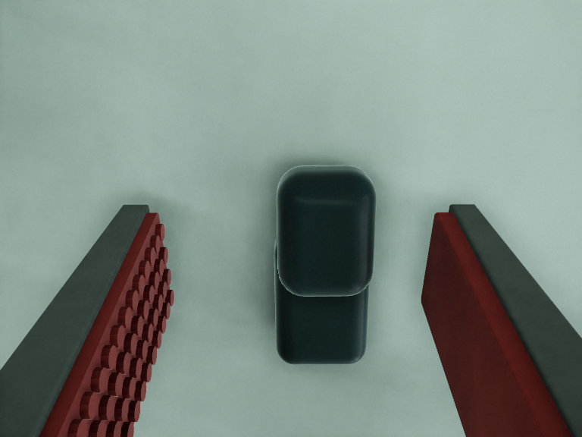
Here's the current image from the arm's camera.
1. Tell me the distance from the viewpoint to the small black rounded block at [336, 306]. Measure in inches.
4.2 in
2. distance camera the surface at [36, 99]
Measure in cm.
10.5 cm
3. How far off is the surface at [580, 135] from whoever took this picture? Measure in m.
0.108 m
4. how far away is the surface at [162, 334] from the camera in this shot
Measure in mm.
124 mm
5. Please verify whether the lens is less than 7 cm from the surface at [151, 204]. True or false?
false
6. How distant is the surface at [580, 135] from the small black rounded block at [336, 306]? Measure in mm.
62 mm
